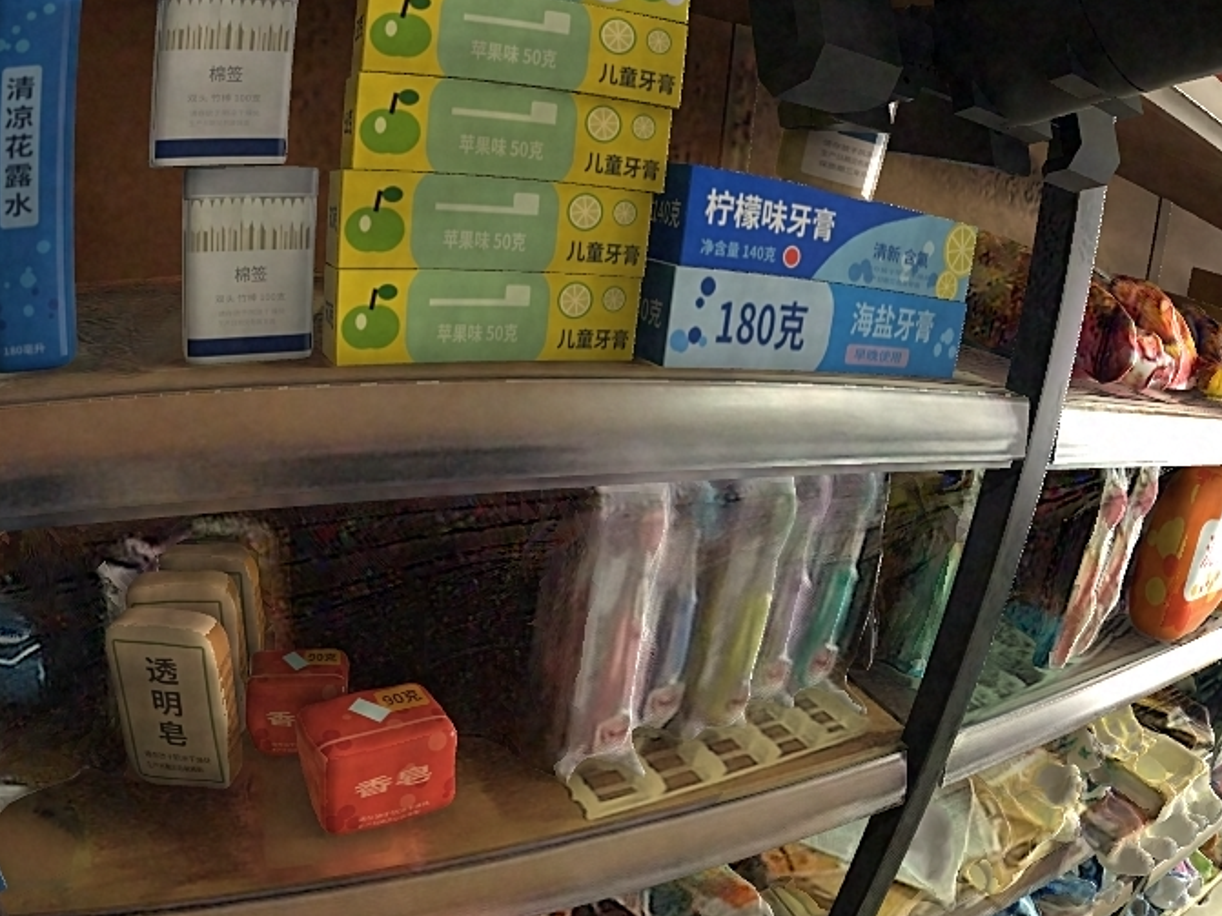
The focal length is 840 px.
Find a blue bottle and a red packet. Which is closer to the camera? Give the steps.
Blue bottle: at (33, 139), depth ≈ 26.8 cm
Red packet: at (370, 773), depth ≈ 45.4 cm
Depths: 26.8 < 45.4
Closer: blue bottle
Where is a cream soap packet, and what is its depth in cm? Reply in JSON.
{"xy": [179, 671], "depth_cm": 44.5}
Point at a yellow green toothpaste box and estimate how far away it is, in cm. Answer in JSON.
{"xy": [625, 66], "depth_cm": 32.6}
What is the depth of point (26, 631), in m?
0.481
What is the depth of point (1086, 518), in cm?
63.2
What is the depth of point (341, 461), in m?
0.315
